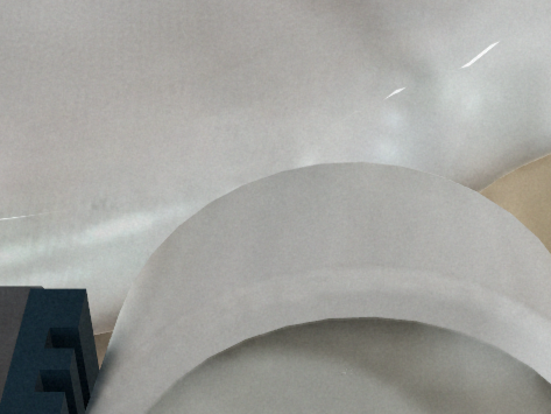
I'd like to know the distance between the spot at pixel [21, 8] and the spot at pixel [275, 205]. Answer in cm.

The distance of the spot at pixel [21, 8] from the spot at pixel [275, 205] is about 11.2 centimeters.

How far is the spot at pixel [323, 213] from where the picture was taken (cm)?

In this image, the depth of the spot at pixel [323, 213] is roughly 7.8 centimeters.

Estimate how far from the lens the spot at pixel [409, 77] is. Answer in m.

The camera is separated from the spot at pixel [409, 77] by 0.136 meters.

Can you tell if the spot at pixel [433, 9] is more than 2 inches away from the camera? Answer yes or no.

yes

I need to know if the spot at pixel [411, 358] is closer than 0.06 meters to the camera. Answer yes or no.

no

